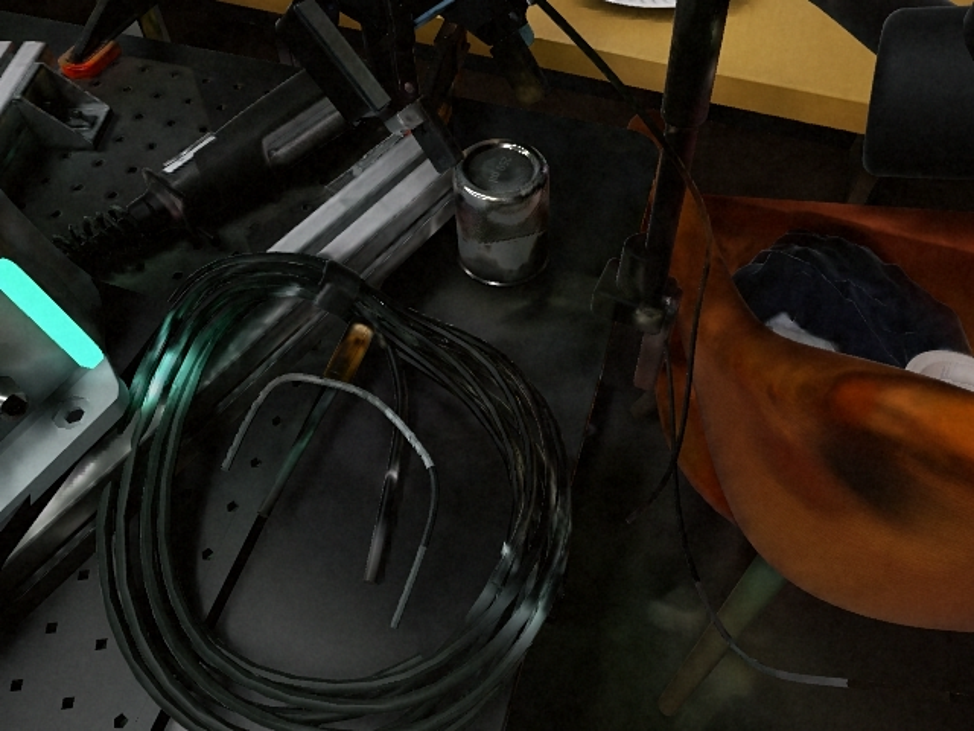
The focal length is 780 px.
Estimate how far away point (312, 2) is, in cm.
35.7
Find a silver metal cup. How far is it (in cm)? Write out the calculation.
Pixel: (507, 221)
Opposite edges: (500, 138), (503, 287)
Size in pixels = √((503 − 500)² + (287 − 138)²) = 149 px
Physical size ≈ 8.6 cm
Distance from the camera = focal length × physical size ÷ size in pixels = 780 × 8.6 ÷ 149 = 45.0 cm
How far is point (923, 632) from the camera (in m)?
1.078
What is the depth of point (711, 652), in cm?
92.0
